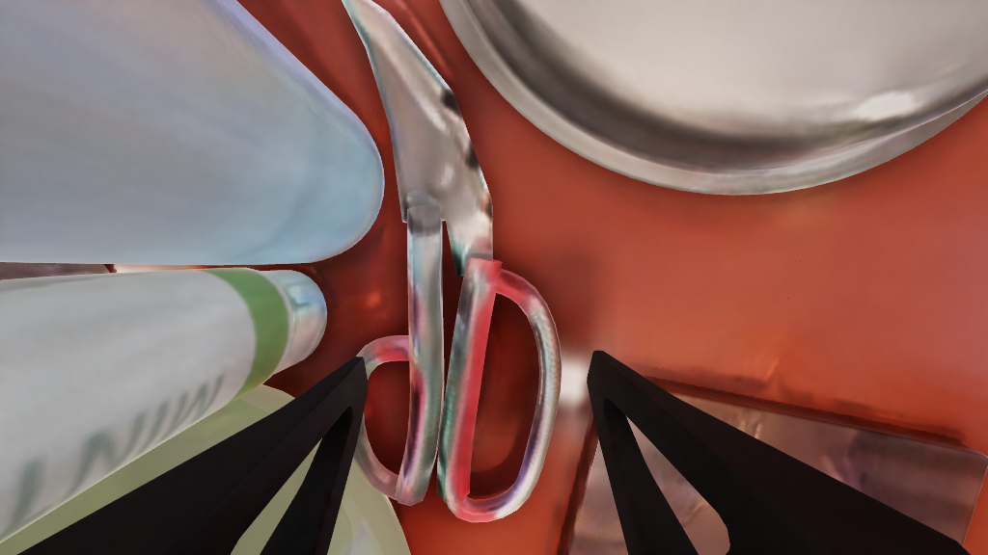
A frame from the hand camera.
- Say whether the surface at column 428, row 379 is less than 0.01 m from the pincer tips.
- nope
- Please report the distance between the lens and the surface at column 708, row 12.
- 0.099 m
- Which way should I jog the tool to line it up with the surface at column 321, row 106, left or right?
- left
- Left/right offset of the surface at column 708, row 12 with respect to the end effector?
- 0.068 m right
